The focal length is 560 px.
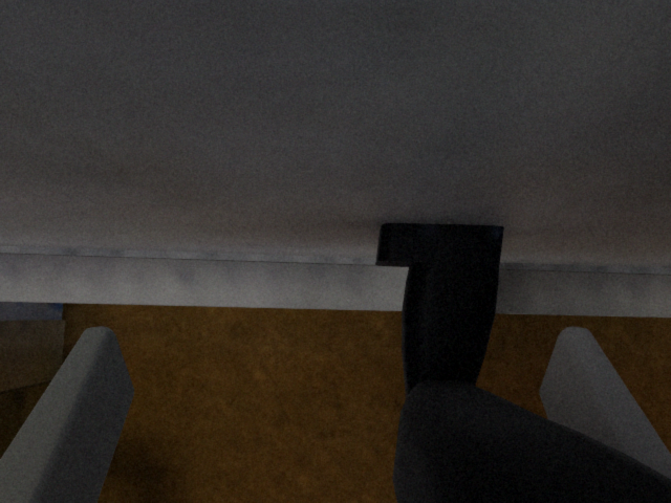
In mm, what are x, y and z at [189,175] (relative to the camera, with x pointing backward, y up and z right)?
(-98, 13, -25)

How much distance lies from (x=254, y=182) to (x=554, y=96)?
5.8 centimetres

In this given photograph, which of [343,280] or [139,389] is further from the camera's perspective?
[139,389]

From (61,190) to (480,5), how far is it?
3.94 inches

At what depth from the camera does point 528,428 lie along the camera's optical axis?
0.080 metres

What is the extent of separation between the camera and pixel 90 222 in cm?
16.3

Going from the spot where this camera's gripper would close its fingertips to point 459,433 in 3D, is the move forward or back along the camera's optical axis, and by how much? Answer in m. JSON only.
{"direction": "back", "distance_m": 0.028}

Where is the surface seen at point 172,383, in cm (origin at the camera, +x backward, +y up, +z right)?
(-48.6, -11.3, -14.0)

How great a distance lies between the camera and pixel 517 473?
2.26 inches

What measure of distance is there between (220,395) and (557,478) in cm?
45.7

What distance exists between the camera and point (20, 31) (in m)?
0.047

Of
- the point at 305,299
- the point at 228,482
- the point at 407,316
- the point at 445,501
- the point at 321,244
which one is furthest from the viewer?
the point at 228,482

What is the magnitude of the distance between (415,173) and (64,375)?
65mm

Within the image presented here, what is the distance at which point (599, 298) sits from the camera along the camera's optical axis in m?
0.252

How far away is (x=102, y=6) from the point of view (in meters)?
0.042

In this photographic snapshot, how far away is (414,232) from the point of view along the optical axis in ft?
0.475

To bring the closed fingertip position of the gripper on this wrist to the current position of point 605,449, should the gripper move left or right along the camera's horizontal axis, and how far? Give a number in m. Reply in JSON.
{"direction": "right", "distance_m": 0.033}

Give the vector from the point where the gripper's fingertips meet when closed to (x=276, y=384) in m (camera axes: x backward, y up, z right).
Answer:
(-0.379, -0.094, -0.051)

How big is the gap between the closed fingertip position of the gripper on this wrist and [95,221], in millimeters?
92

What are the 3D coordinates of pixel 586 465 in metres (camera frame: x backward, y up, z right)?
(-0.060, -0.023, 0.027)

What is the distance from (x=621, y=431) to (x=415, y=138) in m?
0.052

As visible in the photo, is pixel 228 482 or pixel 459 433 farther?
pixel 228 482

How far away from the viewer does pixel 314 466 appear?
479mm

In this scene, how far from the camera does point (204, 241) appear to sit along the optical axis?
0.204 meters

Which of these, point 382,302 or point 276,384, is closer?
point 382,302

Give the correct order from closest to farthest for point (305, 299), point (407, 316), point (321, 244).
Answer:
point (407, 316) → point (321, 244) → point (305, 299)

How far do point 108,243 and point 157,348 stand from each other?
286 millimetres
